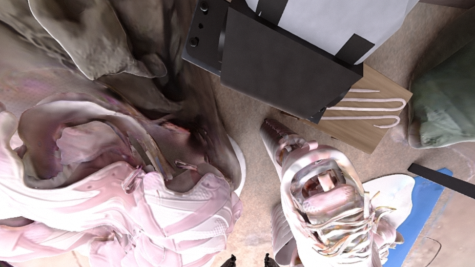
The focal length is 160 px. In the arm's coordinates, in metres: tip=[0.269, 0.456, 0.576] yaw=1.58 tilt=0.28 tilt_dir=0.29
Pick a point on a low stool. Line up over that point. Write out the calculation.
Low stool: pixel (358, 139)
Spot straight below the gripper: (243, 133)
Offset right in the image ≈ 0.315 m
Offset up in the image ≈ 0.018 m, after correcting for the viewing angle (in raw pixels, the point is below the landing spot)
Image right, in the arm's axes = (cos(yaw), sin(yaw)) = (cos(1.58), sin(1.58)) = (-0.009, 1.000)
Image up, in the arm's axes = (-sin(yaw), cos(yaw)) = (-1.000, -0.009)
Move = offset right × image right + offset up × image up = 0.315 × (-0.009, 1.000) + 0.018 × (-1.000, -0.009) = (-0.021, 0.315) m
Target = tip + move = (0.269, 0.456) + (-0.021, 0.315) = (0.248, 0.771) m
Length of the move = √((-0.021)² + 0.315²) = 0.316 m
Lined up before moving (within 0.02 m)? 0.316 ≥ 0.02, so no
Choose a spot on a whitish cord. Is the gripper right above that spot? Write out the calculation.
Whitish cord: pixel (351, 108)
Spot straight below the gripper: (243, 133)
Offset right in the image ≈ 0.275 m
Offset up in the image ≈ 0.100 m
Image right, in the arm's axes = (cos(yaw), sin(yaw)) = (cos(1.58), sin(1.58)) = (-0.009, 1.000)
Image up, in the arm's axes = (-sin(yaw), cos(yaw)) = (-1.000, -0.009)
Move = offset right × image right + offset up × image up = 0.275 × (-0.009, 1.000) + 0.100 × (-1.000, -0.009) = (-0.102, 0.274) m
Target = tip + move = (0.269, 0.456) + (-0.102, 0.274) = (0.167, 0.730) m
Length of the move = √((-0.102)² + 0.274²) = 0.292 m
Lined up (within 0.02 m)? 0.292 ≥ 0.02, so no
